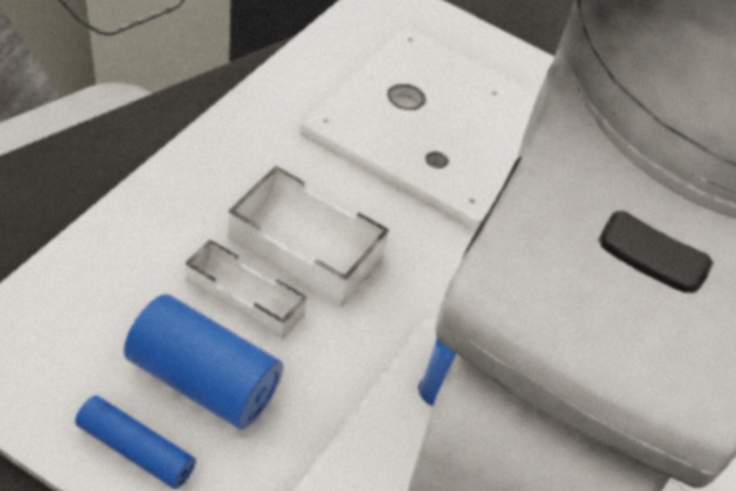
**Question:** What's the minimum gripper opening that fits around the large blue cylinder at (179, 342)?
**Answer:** 33 mm

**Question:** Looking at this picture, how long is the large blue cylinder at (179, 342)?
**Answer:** 66 mm

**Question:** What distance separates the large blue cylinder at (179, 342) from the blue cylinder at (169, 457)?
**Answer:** 46 mm

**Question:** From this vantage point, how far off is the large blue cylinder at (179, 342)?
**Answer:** 386 mm

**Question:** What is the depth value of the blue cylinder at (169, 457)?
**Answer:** 374 mm

